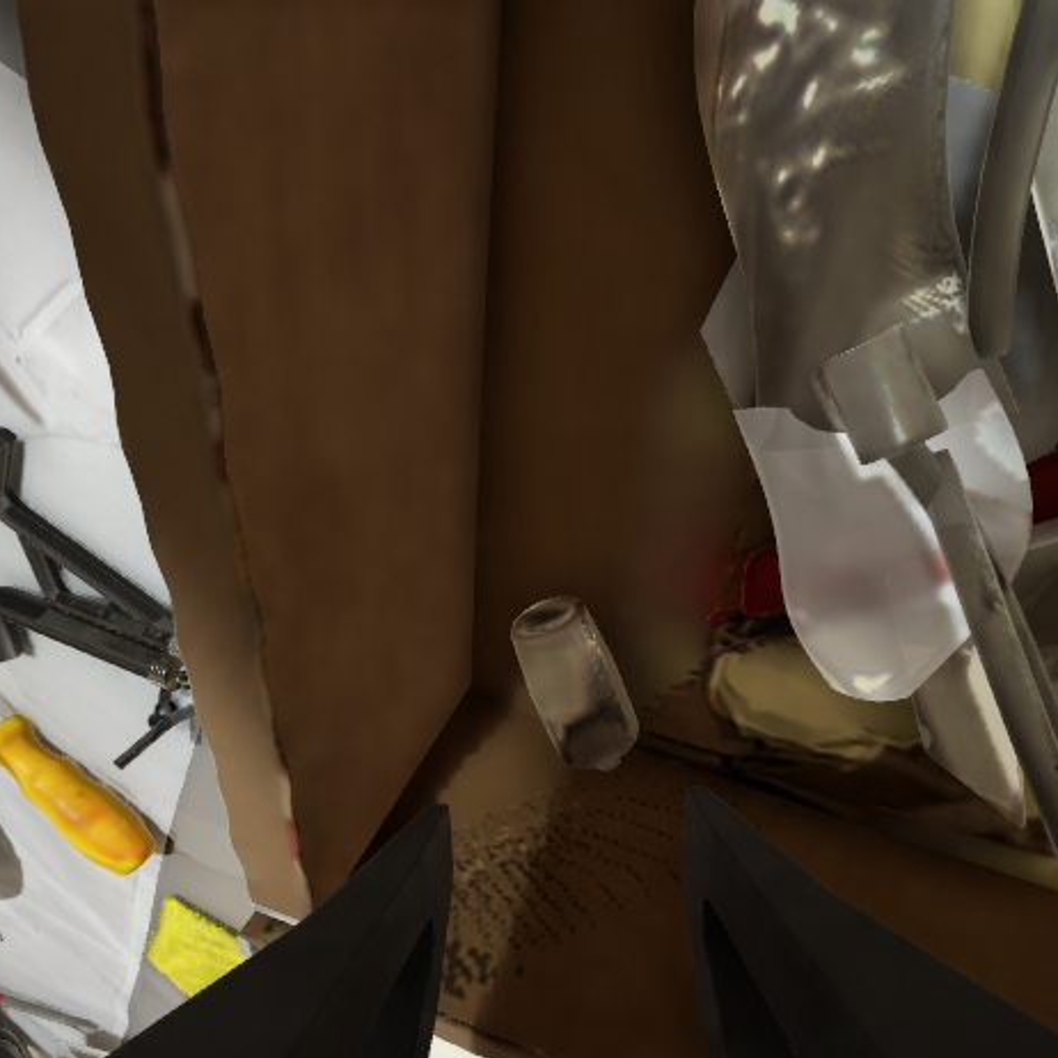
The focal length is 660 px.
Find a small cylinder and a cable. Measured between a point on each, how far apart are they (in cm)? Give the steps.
Small cylinder: at (575, 724), depth ≈ 12.9 cm
Cable: at (988, 324), depth ≈ 7.1 cm
Offset across the image ≈ 7.3 cm
Depth offset = 12.9 − 7.1 = 5.8 cm
Straight-line distance = √(offset across the image² + depth offset²) = √(7.3² + 5.8²) = 9.3 cm
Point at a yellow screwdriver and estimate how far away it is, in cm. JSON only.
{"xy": [17, 749], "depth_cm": 23.0}
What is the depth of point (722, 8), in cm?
7.0
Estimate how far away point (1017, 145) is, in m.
0.06
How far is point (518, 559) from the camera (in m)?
0.14
